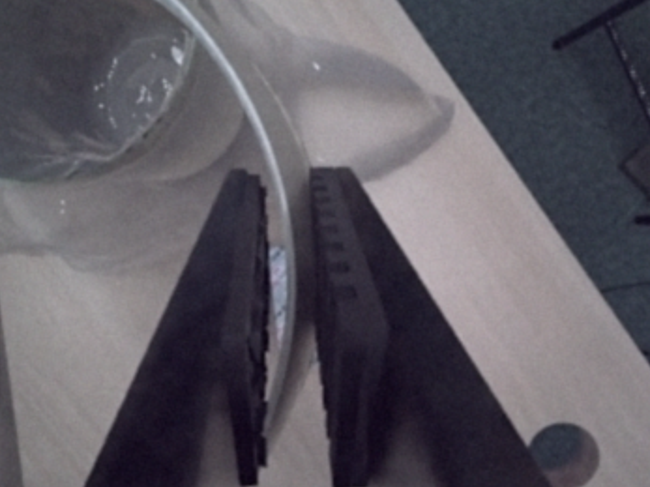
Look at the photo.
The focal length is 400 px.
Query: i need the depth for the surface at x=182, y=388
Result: 2.9cm
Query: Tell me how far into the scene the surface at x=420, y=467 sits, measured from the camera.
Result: 2.8cm
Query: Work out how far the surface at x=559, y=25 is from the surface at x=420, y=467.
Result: 110.1cm
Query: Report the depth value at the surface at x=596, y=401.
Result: 30.0cm
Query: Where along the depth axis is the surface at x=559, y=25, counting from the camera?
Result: 86.8cm
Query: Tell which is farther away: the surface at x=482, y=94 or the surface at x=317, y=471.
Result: The surface at x=482, y=94
